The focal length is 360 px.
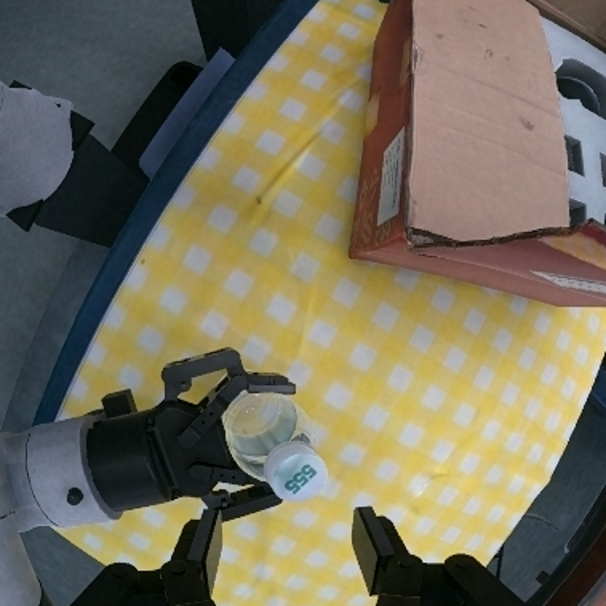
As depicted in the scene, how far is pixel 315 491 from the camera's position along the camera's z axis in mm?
182

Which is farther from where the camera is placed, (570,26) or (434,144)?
(570,26)

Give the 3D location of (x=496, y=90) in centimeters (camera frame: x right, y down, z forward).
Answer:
(16.9, -17.5, 24.0)

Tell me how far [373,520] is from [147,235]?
372mm

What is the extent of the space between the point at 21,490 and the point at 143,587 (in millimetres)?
175

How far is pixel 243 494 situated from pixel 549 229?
0.915ft

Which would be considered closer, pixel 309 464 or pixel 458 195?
pixel 309 464

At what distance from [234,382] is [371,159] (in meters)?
0.255

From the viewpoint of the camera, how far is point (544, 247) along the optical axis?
113 mm

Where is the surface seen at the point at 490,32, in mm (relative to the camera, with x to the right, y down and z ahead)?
(183, -246, 241)

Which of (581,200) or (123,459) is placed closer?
(123,459)

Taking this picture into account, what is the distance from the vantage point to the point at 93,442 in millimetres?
212

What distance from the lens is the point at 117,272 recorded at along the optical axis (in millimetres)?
385

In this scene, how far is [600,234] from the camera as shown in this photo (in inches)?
3.23

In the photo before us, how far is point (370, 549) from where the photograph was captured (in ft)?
0.367

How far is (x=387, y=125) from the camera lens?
0.968 ft

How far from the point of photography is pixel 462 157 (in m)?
0.238
